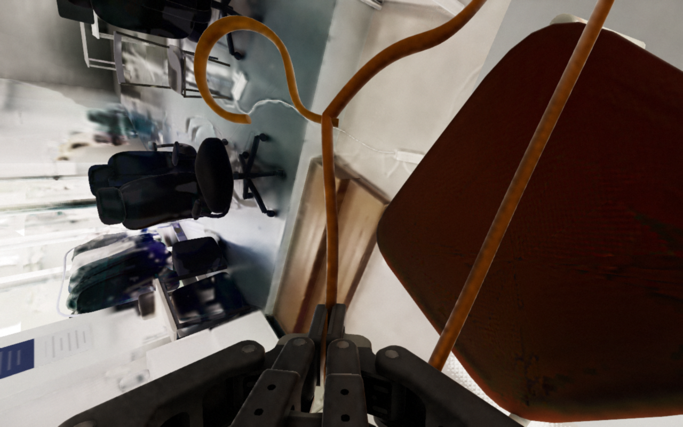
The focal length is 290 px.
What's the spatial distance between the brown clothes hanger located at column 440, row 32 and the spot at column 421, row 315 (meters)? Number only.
1.946
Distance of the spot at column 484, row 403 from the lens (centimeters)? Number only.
8.3
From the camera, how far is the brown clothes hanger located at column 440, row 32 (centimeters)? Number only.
15.5
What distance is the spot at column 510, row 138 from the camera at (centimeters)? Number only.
30.6
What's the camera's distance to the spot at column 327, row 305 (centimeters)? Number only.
14.9
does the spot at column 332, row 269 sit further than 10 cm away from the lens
Yes
